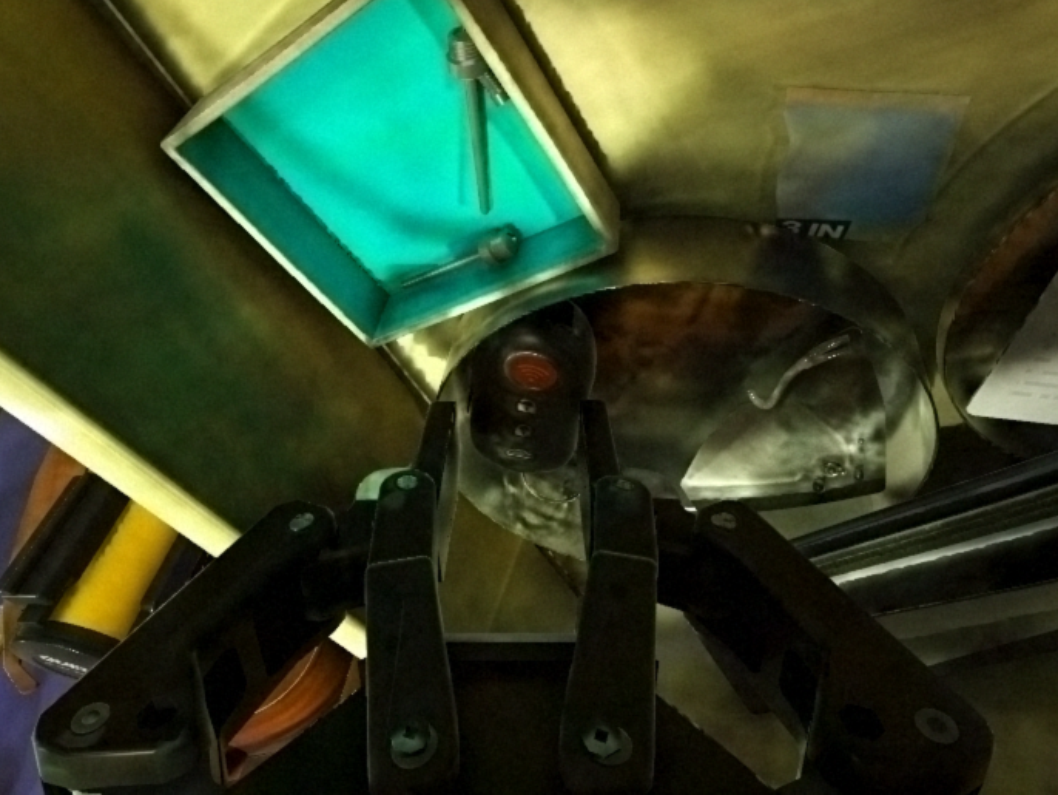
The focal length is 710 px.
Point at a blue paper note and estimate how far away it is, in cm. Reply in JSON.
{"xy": [876, 144], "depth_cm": 14.1}
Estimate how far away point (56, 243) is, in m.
0.127
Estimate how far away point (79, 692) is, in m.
0.105
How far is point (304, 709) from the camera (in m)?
0.560
